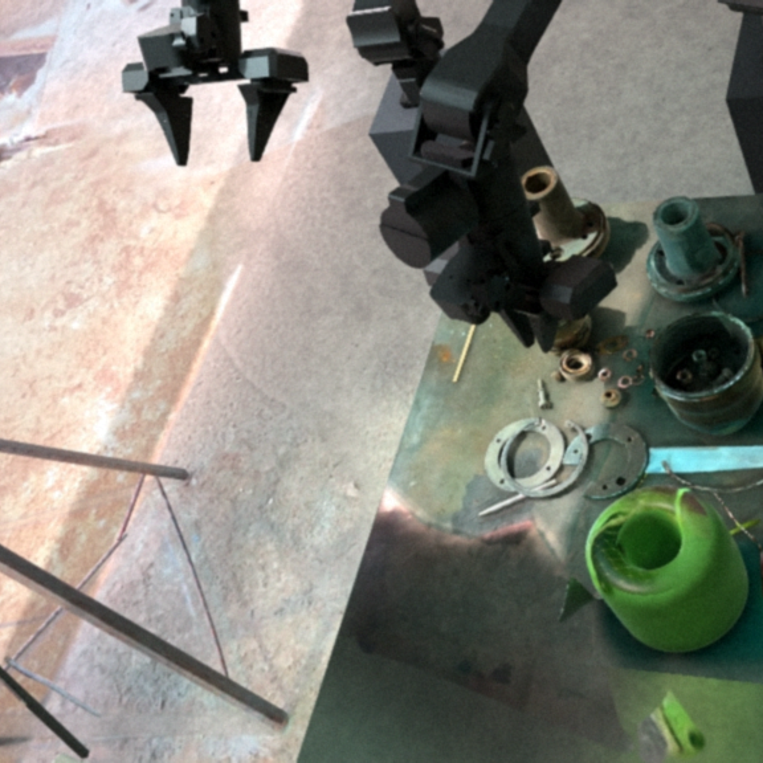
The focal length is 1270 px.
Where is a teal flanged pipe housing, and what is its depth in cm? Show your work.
Position in the image: (701, 254)
Edges: (654, 228), (724, 287)
Span in pixels = sqrt((724 - 654)**2 + (287 - 228)**2) = 92 px
True span ~ 9.2 cm
Depth = focal length * true span / span in pixels = 1270 * 9.2 / 92 = 127.0 cm
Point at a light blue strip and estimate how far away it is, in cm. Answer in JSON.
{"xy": [738, 455], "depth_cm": 114.2}
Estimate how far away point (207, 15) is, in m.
1.184
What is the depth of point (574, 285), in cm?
105.8
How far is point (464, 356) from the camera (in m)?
1.332
